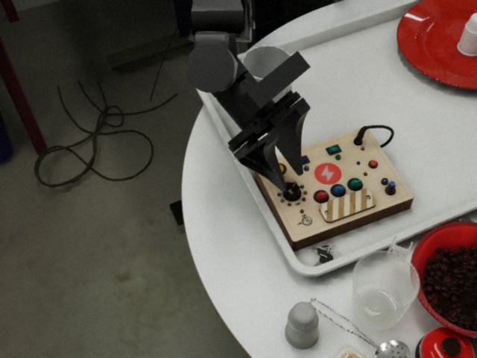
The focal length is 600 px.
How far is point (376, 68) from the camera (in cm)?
107.7
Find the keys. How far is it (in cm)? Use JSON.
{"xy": [323, 249], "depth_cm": 85.8}
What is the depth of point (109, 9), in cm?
239.1
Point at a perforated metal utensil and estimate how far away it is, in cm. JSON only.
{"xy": [393, 342], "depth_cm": 78.1}
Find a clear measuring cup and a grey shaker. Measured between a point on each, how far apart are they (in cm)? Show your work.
Clear measuring cup: at (385, 273), depth ≈ 80.5 cm
Grey shaker: at (305, 328), depth ≈ 74.6 cm
Gap across the image ≈ 12.7 cm
Depth gap = 80.5 - 74.6 = 5.9 cm
Distance = sqrt(gap across the image^2 + depth gap^2) = sqrt(12.7^2 + 5.9^2) = 14.0 cm
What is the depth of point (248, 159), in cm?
83.2
